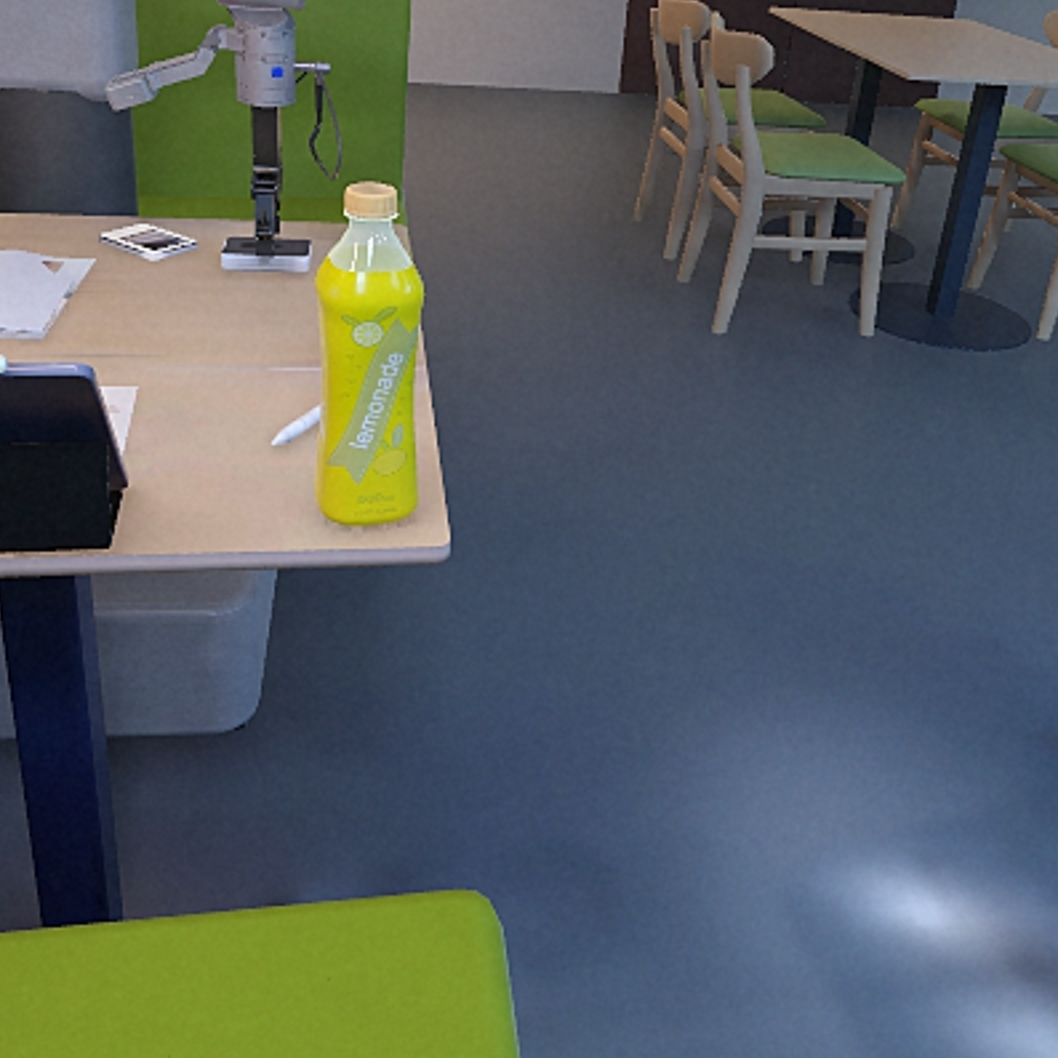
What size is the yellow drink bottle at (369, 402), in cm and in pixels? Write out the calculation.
Physical span ≈ 20.5 cm
Edges: (369, 219), (369, 525)
Apparent span = 525 − 219 = 306 px
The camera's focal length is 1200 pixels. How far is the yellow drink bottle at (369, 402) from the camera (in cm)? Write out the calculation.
Distance = focal length × physical span ÷ apparent span = 1200 × 20.5 ÷ 306 = 80.4 cm
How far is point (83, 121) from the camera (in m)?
1.40
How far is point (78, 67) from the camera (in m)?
1.36
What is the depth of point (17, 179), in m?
1.41
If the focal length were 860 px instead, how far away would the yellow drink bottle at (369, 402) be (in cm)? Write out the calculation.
Distance = focal length × physical span ÷ apparent span = 860 × 20.5 ÷ 306 = 57.6 cm
